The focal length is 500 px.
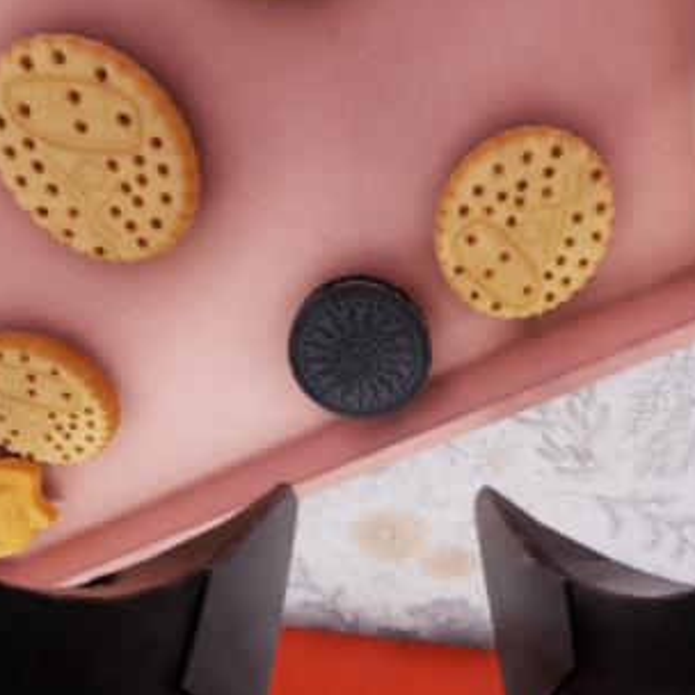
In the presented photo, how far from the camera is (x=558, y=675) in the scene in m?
0.07

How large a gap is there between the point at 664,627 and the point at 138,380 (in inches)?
7.10

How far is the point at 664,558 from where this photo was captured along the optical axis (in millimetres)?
233

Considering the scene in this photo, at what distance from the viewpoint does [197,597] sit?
7.6 centimetres

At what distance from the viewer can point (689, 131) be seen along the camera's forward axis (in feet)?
0.47

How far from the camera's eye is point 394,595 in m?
0.26

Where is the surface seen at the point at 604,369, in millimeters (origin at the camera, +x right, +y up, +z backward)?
(82, -11, -149)

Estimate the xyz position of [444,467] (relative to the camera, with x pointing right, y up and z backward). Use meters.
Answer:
(0.047, -0.061, -0.217)

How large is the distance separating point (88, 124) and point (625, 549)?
0.913 ft

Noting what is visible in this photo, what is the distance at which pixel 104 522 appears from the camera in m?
0.22

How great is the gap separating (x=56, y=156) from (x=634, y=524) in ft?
0.88

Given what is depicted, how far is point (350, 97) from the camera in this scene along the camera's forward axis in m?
0.15

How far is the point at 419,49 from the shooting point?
143 mm

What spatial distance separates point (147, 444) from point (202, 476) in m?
0.02
